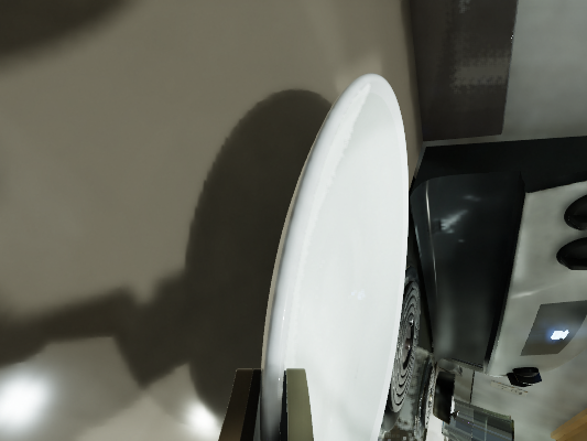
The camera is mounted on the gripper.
Input: distance from camera to the surface at <514, 347> in mm?
Output: 598
Input: Assess if the range knob at <584, 259> is at a larger distance from the camera than the white plate at <336, 264>.
Output: Yes
Input: For the surface at <377, 189> and the surface at <220, 377>, which is farther from the camera?
Output: surface at <377, 189>
Input: Estimate the camera's range to the surface at <572, 322>. In mm, please.
Output: 500
Input: Seen from the camera, which is farther off, the surface at <498, 66> or the surface at <357, 41>?
Output: surface at <498, 66>
Input: Need depth of the surface at <346, 13> from the camera. In mm, please.
Output: 196
